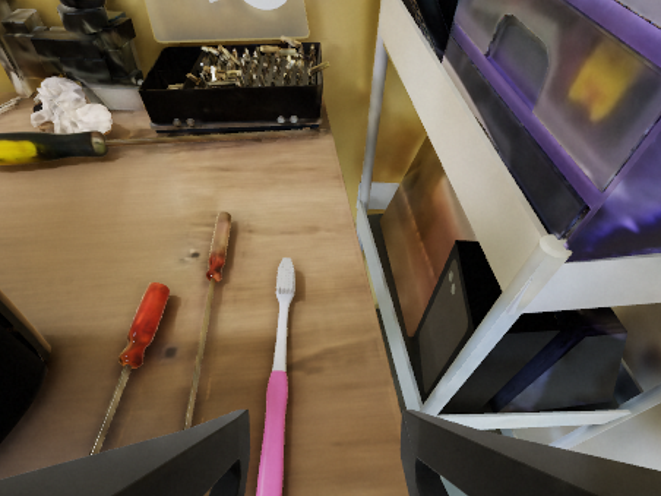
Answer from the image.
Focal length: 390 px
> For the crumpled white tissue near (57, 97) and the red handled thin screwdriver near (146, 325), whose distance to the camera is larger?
The crumpled white tissue.
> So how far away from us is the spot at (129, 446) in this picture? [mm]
Approx. 56mm.
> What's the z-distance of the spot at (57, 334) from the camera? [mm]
Approx. 233mm.
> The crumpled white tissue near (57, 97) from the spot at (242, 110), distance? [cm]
Approx. 17.5cm.
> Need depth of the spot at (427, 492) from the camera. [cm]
Approx. 8.7cm.
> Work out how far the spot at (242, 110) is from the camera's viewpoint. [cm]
Approx. 37.6cm.
